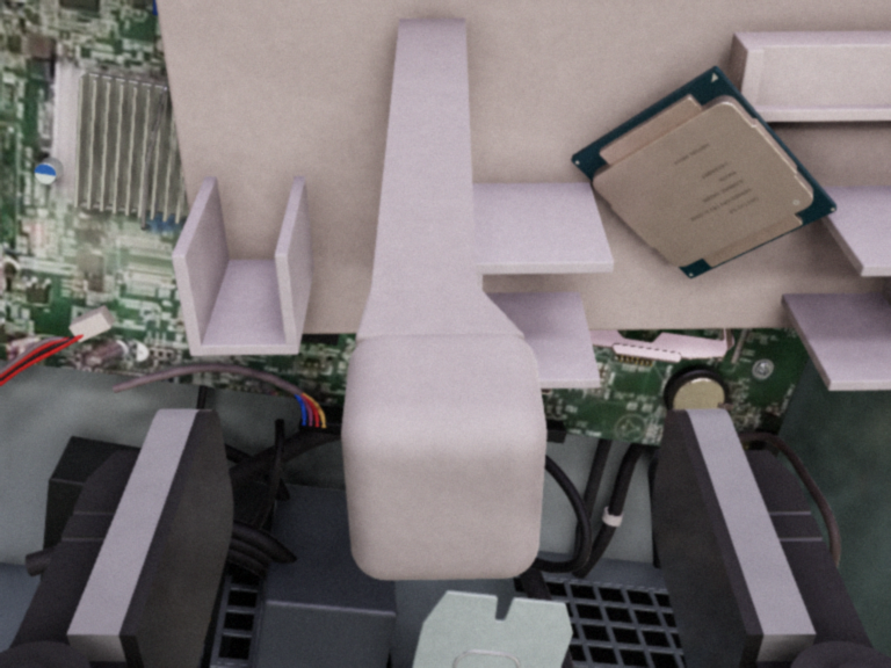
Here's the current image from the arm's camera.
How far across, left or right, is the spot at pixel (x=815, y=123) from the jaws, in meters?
0.096m to the right
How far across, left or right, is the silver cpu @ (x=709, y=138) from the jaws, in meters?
0.065m to the right
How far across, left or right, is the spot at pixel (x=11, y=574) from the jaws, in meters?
0.176m to the left
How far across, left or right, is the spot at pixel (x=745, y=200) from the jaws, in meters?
0.077m to the right
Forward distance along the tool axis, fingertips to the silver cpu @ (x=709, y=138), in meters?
0.127m
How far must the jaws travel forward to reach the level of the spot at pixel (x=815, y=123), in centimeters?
14.4cm
